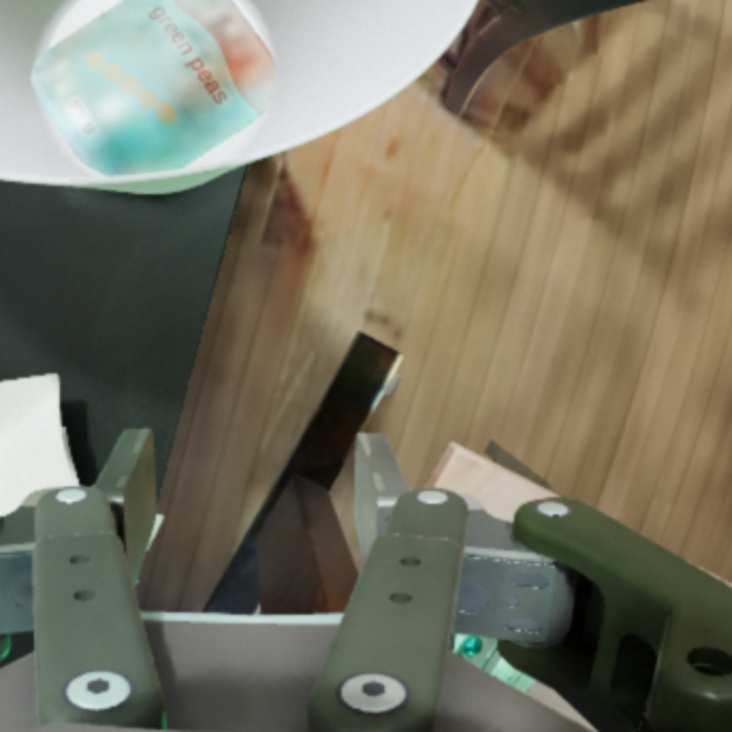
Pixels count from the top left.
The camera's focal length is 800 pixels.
So how far is the point at [515, 203] from the point at [75, 560] in meters?
The direct distance between the point at [515, 203] and the point at [75, 560] works out to 1.29 metres.
How far away from the viewer does the point at [37, 346] sit in meters?
From the look of it, the point at [37, 346] is 0.50 metres from the camera.
Tell me how far into the scene the point at [75, 560] sits, measured from the camera. Give it in meters.
The camera is separated from the point at [75, 560] by 0.09 metres.
Could you estimate how far the point at [515, 203] is from the camera in meters?
The point at [515, 203] appears at a camera distance of 1.32 metres.
Estimate depth: the point at [617, 677]. Give it in meters.
Seen from the camera, the point at [617, 677] lies at a depth of 0.10 metres.
Camera distance of the point at [355, 378] in meters?
Relative to the camera, the point at [355, 378] sits at a depth of 1.23 metres.
